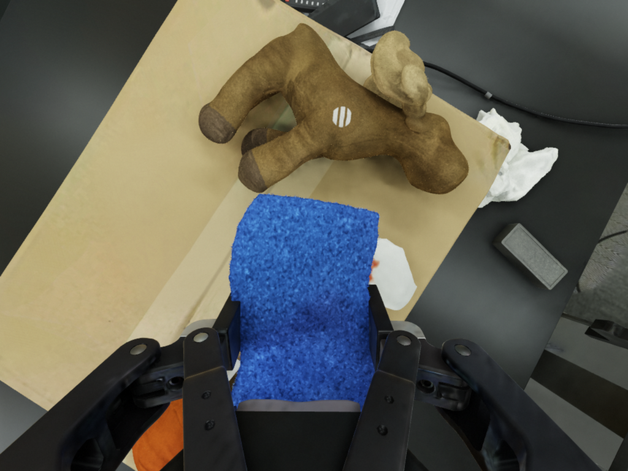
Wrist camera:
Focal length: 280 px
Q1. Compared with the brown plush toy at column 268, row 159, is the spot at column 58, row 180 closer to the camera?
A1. no

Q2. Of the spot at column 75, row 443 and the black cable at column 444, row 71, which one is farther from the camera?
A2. the black cable at column 444, row 71

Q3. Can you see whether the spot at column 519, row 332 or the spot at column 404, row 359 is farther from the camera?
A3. the spot at column 519, row 332

